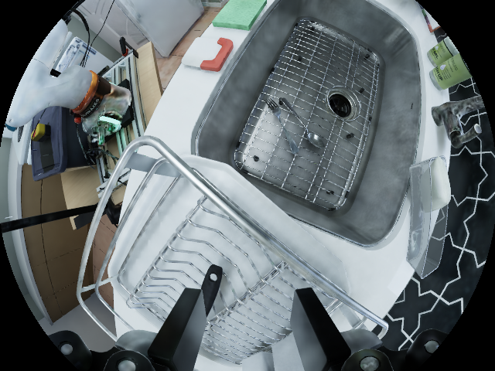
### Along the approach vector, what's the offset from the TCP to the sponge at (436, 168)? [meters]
0.086 m

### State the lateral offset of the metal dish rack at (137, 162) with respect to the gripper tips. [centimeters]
Left by 10.6 cm

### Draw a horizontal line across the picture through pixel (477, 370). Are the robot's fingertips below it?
No

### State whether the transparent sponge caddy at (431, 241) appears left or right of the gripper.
Right

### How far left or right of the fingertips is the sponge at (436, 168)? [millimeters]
Right by 286 mm

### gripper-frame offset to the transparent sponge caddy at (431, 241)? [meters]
Right by 0.380 m / down by 0.066 m / forward by 0.132 m

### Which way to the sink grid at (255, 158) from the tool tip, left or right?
Right

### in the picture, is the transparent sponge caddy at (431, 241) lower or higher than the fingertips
Higher

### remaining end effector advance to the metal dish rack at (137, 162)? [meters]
0.081 m

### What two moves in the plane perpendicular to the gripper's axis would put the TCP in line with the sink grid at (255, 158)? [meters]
Right by 0.021 m / up by 0.118 m

